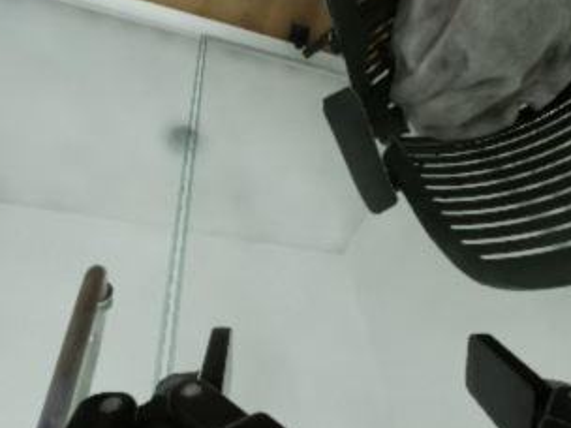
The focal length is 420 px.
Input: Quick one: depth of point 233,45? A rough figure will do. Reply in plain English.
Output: Point 233,45 lies at roughly 116 centimeters from the camera.
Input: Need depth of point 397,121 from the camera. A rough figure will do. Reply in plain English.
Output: The range from the camera to point 397,121 is 87 centimeters.
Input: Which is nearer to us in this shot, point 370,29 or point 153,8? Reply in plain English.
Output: For point 370,29 versus point 153,8, closer to the camera is point 370,29.
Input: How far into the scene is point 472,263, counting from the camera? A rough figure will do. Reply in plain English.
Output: The photo places point 472,263 at a depth of 59 centimeters.
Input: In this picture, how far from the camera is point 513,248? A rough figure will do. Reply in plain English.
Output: From the lens, point 513,248 is about 62 centimeters away.
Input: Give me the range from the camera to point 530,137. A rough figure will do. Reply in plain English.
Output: Along the camera's viewing axis, point 530,137 is 72 centimeters out.
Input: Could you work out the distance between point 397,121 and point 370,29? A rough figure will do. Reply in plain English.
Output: The distance from point 397,121 to point 370,29 is 20 centimeters.
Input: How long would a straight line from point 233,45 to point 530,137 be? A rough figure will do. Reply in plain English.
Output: The Euclidean distance from point 233,45 to point 530,137 measures 79 centimeters.
